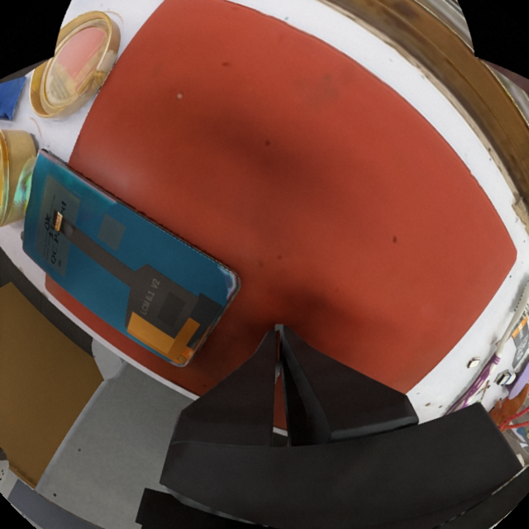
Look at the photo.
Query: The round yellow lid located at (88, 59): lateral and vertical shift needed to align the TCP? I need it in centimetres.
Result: 10.0 cm left, 15.1 cm up.
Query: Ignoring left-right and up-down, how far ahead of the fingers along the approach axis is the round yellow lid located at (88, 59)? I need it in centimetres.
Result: 0.8 cm.
